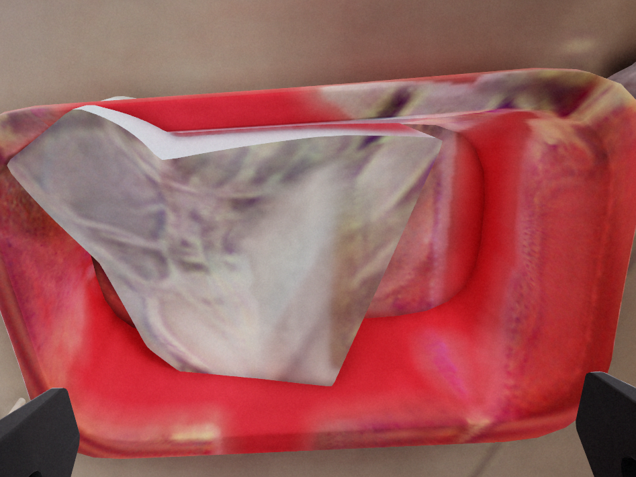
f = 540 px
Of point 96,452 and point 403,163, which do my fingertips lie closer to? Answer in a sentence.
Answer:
Point 403,163 sits closer.
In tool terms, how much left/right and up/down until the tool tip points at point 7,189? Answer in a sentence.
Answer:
I'd say 0.107 m to the left and 0.007 m up.
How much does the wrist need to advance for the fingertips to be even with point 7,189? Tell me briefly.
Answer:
Estimated 0.093 m.
